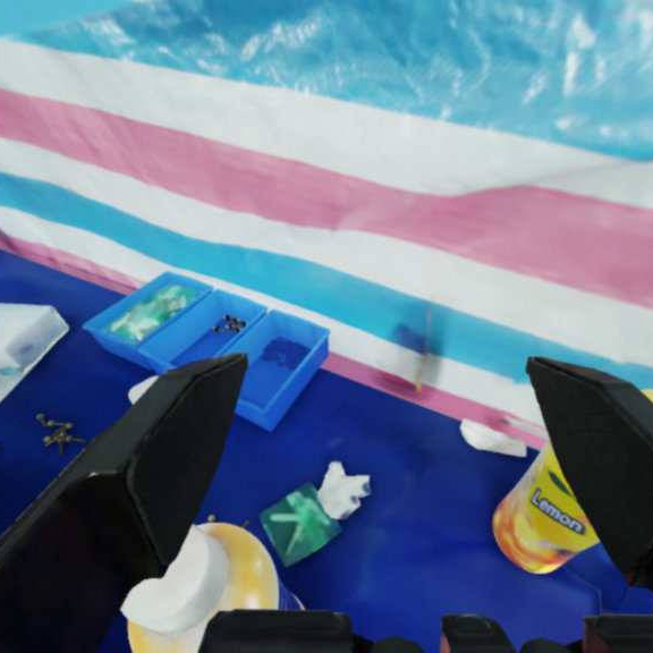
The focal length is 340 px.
1. The green small packet located at (295,527): how do the jaws need to move on all three axes to get there?
Move 7.2cm to the left, 25.3cm down and 10.3cm forward.
2. Looking at the image, is the white tissue located at (508,442) situated on the gripper's left or right?
Right, that's it.
3. How far up or down in the gripper frame must the TCP shift to be aligned with the white tissue located at (508,442)?
Go 22.8cm down.
4. Does the end effector need a leftward or rightward shift to align with the blue bin located at (266,386)?
That's left.
5. Checking alignment with the spot at (310,323): does the arm go left or right?
Left, that's it.
